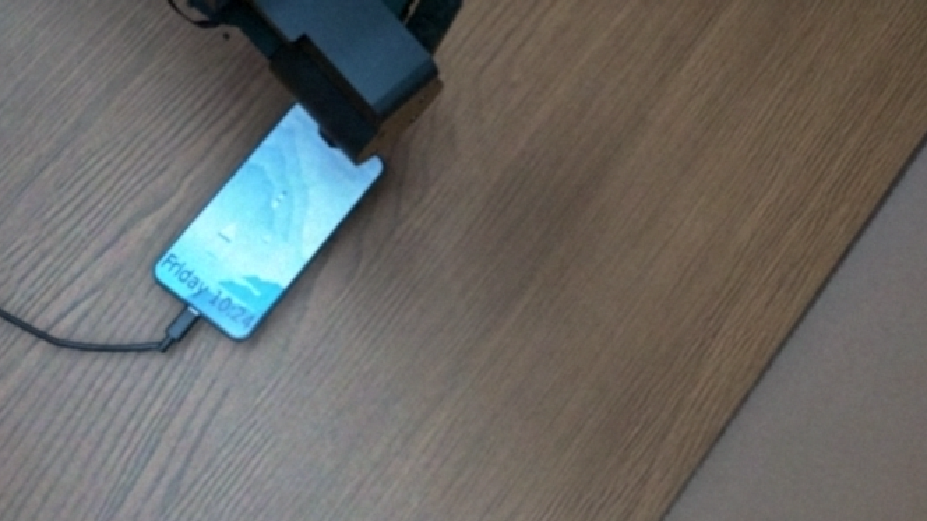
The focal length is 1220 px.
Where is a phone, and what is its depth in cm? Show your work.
Pixel: (295, 179)
Endpoints: (224, 183), (315, 258)
Size in the image = √((315 − 224)² + (258 − 183)²) = 118 px
Real size ≈ 7.7 cm
Depth = focal length × real size ÷ size in the image = 1220 × 7.7 ÷ 118 = 79.6 cm
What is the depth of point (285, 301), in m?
0.80
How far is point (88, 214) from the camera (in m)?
0.78
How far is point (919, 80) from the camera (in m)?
0.93
